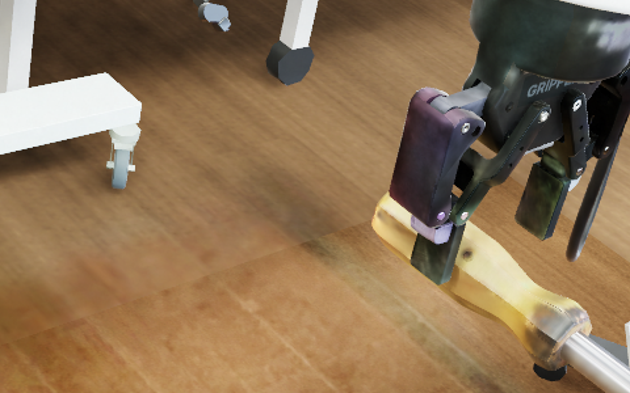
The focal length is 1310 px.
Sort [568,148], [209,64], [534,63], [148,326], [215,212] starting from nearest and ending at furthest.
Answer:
[534,63]
[568,148]
[148,326]
[215,212]
[209,64]

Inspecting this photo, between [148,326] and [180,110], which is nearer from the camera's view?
[148,326]

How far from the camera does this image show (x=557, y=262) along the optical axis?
218.0 centimetres

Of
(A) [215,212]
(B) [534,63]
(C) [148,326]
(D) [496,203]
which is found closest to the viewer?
(B) [534,63]

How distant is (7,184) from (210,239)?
328 millimetres

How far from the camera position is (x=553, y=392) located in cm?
189.5

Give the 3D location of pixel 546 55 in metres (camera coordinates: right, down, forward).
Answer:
(0.098, -0.060, 0.557)

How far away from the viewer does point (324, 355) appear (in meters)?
1.857

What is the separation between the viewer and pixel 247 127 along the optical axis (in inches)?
91.82

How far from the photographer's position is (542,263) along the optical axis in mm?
2168

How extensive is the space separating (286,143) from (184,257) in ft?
1.353

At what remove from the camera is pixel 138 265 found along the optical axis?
6.361ft

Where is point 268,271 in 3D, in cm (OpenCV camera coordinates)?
(-7.1, 11.5, 199.2)

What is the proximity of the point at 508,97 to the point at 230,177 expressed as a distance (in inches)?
64.03

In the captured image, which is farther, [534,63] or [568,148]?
[568,148]

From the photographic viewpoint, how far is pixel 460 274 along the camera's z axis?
0.642m

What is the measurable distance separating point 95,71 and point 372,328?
30.91 inches

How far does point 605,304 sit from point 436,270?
1544mm

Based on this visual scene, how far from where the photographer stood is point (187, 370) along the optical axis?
1771mm

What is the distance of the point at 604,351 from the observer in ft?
1.995

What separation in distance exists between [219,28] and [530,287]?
0.791ft

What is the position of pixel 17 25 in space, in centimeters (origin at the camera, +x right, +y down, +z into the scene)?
(-44.8, -25.8, 198.3)

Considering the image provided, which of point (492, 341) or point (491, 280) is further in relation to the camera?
point (492, 341)
